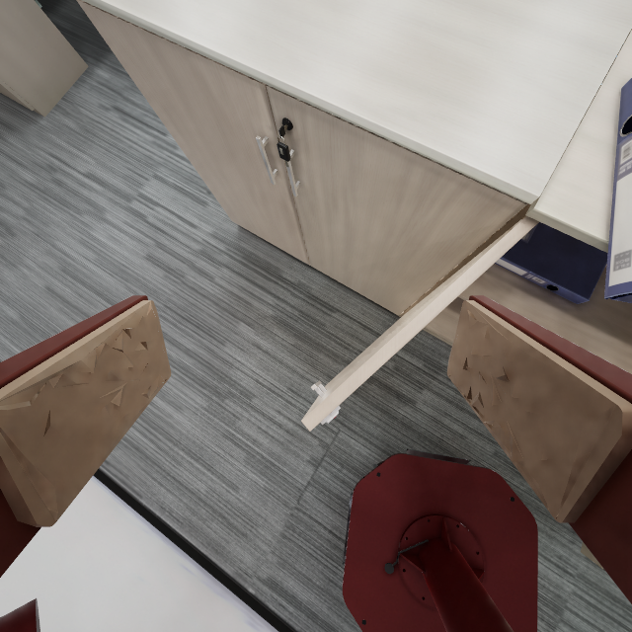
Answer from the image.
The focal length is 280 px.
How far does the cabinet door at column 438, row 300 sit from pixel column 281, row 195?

About 58.0 centimeters.

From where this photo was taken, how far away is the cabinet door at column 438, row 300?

About 37.9 centimeters.

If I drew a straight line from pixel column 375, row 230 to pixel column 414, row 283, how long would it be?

About 23.4 centimeters.

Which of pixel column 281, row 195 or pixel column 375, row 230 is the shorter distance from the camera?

Pixel column 375, row 230.

